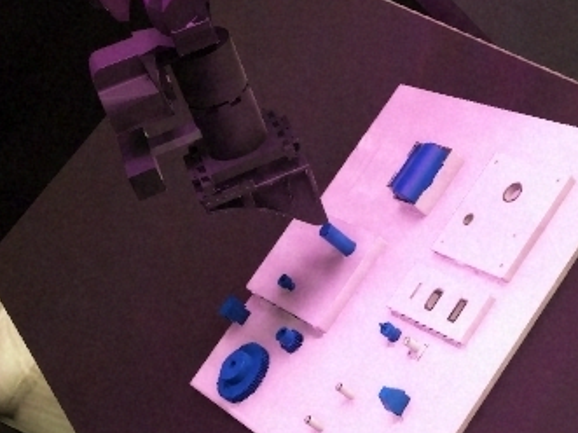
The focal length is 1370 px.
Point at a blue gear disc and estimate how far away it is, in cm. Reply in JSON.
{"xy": [233, 379], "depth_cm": 131.8}
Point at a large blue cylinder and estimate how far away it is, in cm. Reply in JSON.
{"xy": [405, 185], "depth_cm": 129.0}
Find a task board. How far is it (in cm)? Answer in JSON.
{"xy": [505, 213], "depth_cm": 120.8}
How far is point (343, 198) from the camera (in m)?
1.41
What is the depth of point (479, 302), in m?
1.16
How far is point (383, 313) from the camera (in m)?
1.25
